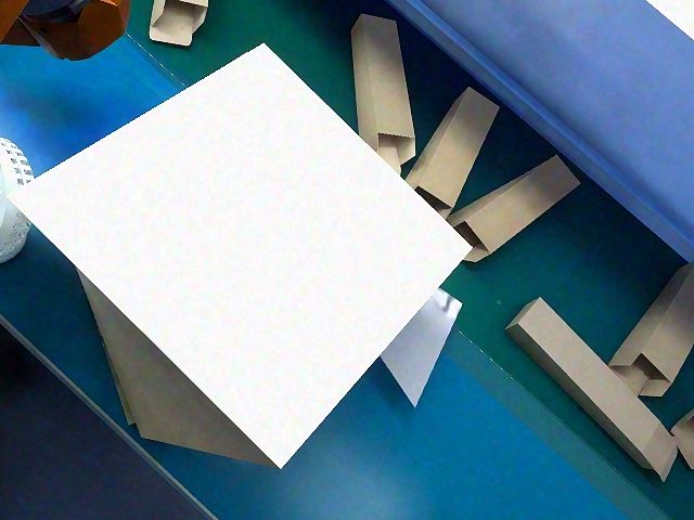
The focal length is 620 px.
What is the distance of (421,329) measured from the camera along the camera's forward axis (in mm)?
856

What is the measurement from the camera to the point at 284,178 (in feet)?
2.219

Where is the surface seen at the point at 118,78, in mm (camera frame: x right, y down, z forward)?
(-344, -274, 934)

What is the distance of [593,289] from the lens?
106.5 cm

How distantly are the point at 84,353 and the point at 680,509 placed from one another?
2.890 ft

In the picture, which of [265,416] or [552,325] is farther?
[552,325]

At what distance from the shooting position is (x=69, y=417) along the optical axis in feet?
4.740

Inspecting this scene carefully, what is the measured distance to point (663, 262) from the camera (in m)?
1.147

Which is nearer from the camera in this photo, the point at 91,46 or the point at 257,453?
the point at 91,46

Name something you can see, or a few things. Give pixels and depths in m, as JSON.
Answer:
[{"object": "large box", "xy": [267, 186], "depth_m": 0.665}, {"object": "long beige cardboard box", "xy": [539, 337], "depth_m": 0.930}, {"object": "large carton", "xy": [150, 381], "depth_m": 0.666}]

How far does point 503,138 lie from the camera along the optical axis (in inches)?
45.42

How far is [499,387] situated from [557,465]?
0.443ft

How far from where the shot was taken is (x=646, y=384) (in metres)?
1.007

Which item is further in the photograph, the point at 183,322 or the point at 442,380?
the point at 442,380

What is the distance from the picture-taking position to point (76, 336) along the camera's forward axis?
0.757m

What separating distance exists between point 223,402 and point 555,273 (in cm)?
69.0

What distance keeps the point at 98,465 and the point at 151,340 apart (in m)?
1.029

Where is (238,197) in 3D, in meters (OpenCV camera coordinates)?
(-0.114, -0.065, 0.648)
